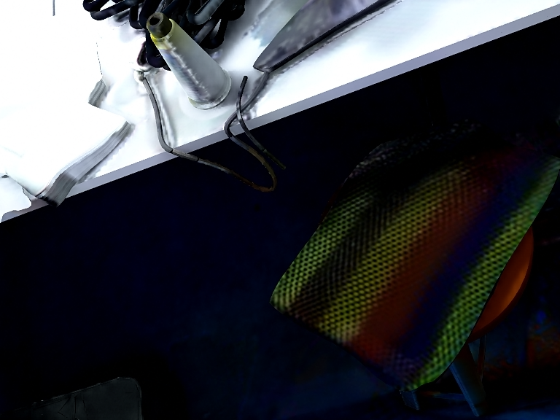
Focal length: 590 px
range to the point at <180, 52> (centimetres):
68
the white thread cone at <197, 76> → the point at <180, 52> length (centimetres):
4
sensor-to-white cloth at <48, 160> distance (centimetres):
77
